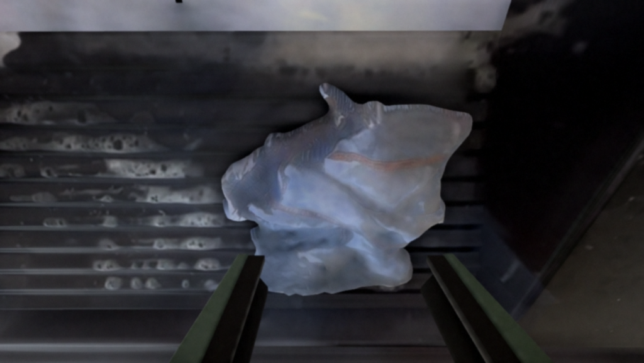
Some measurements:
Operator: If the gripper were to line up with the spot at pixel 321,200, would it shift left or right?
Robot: Left
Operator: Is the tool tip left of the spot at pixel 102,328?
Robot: No
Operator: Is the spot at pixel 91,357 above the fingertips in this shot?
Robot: No
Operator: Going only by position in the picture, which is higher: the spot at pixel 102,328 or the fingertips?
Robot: The fingertips
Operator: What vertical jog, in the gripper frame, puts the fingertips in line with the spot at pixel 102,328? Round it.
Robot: 11 cm down
